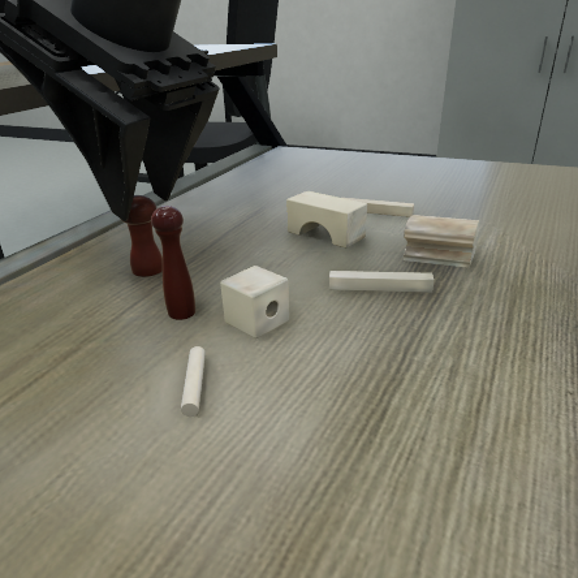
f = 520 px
Which is closer to where the photo was taken from, the light wooden round topped block at (x=441, y=242) or the light wooden dowel at (x=198, y=357)?
The light wooden dowel.
What's the distance from my viewpoint to the wooden stick at (x=345, y=284)?
13.9 inches.
Estimate, in the real 3D scene, the distance from point (x=413, y=167) to the wooden stick at (x=345, y=284).
12.9 inches.
